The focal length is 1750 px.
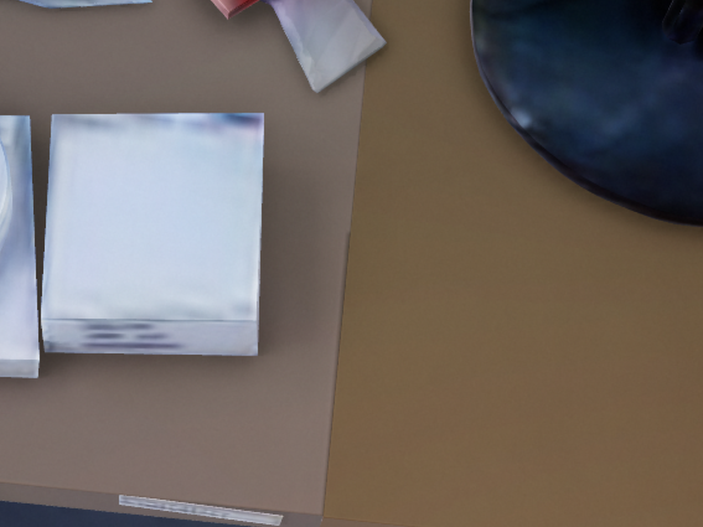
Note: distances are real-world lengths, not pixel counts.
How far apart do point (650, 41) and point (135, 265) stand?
0.889 feet

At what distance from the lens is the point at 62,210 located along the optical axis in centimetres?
73.2

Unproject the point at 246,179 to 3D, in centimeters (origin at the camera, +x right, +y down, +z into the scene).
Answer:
(-4.5, -3.6, 75.0)

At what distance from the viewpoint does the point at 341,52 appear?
821 millimetres

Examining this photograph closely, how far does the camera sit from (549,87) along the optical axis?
812 millimetres

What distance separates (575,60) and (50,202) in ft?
0.839

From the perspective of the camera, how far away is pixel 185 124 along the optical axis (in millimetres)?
758

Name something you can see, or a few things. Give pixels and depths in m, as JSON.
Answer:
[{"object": "small box", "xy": [161, 265], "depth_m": 0.726}]

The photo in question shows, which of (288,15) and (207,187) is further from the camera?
(288,15)

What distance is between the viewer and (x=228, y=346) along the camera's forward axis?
0.742 meters

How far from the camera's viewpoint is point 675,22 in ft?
2.674

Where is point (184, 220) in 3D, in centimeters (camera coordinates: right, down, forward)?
(-7.1, -1.8, 73.7)

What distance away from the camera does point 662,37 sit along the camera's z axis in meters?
0.825

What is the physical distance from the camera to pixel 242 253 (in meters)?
0.734

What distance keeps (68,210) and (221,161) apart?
69 mm

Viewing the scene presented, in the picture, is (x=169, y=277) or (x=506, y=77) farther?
(x=506, y=77)

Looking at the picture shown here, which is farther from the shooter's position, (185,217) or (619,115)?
(619,115)

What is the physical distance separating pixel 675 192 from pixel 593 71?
0.069 metres
